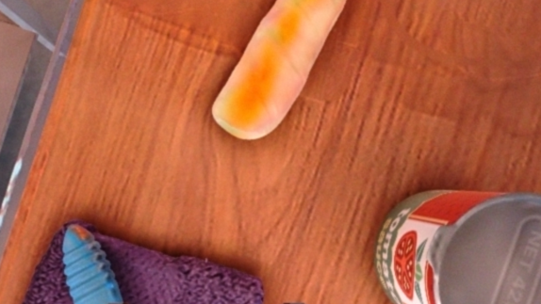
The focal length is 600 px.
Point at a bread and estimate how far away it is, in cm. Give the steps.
Position in the image: (273, 81)
Edge pixels: (257, 28), (314, 61)
Size in the image = √((314 - 257)² + (61 - 28)²) = 66 px
Physical size ≈ 3.2 cm
Depth = focal length × physical size / size in the image = 600 × 3.2 / 66 = 29.1 cm
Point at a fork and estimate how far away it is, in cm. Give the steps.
Position in the image: (81, 274)
Edge pixels: (66, 277), (109, 262)
Size in the image = √((109 - 66)² + (277 - 262)²) = 46 px
Physical size ≈ 2.1 cm
Depth = focal length × physical size / size in the image = 600 × 2.1 / 46 = 27.4 cm
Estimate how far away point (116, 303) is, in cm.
20.1
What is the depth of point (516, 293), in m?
0.22
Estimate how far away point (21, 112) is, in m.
1.04
